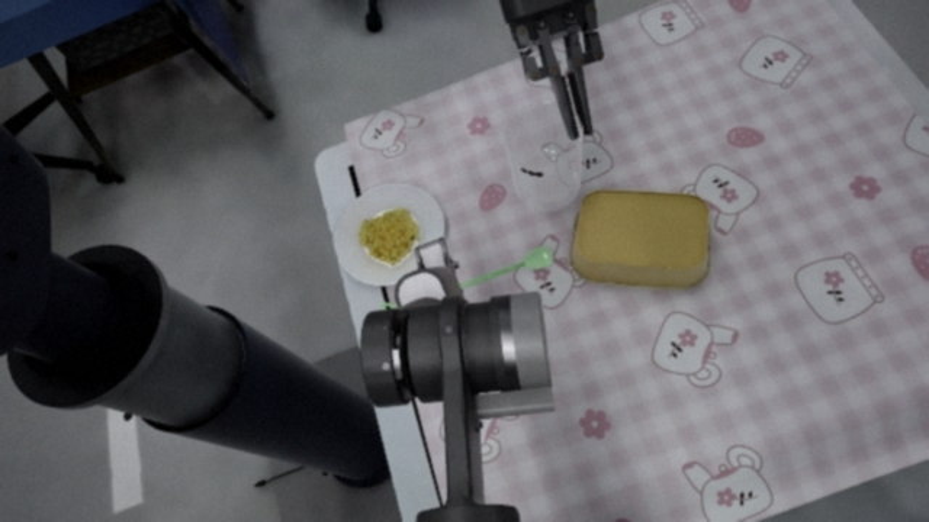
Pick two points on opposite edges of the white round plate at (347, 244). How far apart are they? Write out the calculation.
Actual size ≈ 15.6 cm
Edges: (348, 272), (428, 192)
Size in pixels = √((428 - 348)² + (272 - 192)²) = 113 px
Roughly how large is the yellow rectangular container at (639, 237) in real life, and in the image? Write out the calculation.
Actual size ≈ 16.7 cm
Edges: (572, 236), (711, 243)
Size in pixels = √((711 - 572)² + (243 - 236)²) = 139 px
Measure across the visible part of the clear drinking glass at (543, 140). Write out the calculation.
Actual size ≈ 12.0 cm
Edges: (543, 101), (543, 211)
Size in pixels = 211 - 101 = 110 px
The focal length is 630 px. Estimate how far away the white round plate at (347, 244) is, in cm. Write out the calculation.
Depth = focal length × actual size / size in pixels = 630 × 15.6 / 113 = 87.0 cm
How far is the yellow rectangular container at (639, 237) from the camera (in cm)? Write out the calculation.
Depth = focal length × actual size / size in pixels = 630 × 16.7 / 139 = 75.7 cm
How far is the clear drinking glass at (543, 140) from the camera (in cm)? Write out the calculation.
Depth = focal length × actual size / size in pixels = 630 × 12.0 / 110 = 68.7 cm
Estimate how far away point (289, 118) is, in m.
2.042
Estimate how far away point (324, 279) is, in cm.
177.5
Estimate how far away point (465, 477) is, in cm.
30.3
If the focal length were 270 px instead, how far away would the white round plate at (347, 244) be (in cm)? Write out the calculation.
Depth = focal length × actual size / size in pixels = 270 × 15.6 / 113 = 37.3 cm
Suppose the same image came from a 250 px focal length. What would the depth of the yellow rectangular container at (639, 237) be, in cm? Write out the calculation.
Depth = focal length × actual size / size in pixels = 250 × 16.7 / 139 = 30.0 cm
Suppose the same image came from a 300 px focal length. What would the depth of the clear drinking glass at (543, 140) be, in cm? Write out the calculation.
Depth = focal length × actual size / size in pixels = 300 × 12.0 / 110 = 32.7 cm
